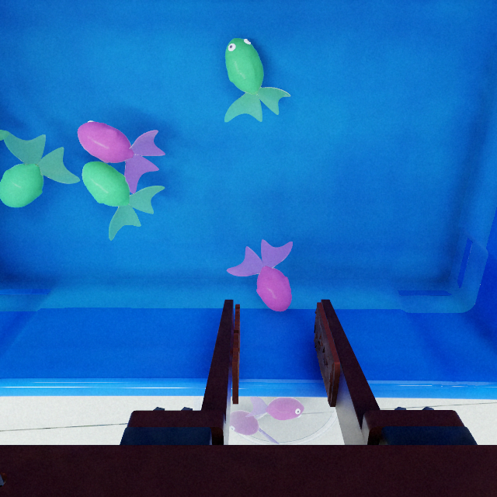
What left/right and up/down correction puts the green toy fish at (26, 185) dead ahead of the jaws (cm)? 11.9cm to the left, 5.6cm up.
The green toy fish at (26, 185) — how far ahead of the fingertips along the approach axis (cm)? Roughly 3.0cm.
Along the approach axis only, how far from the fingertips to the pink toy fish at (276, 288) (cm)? Roughly 2.9cm.
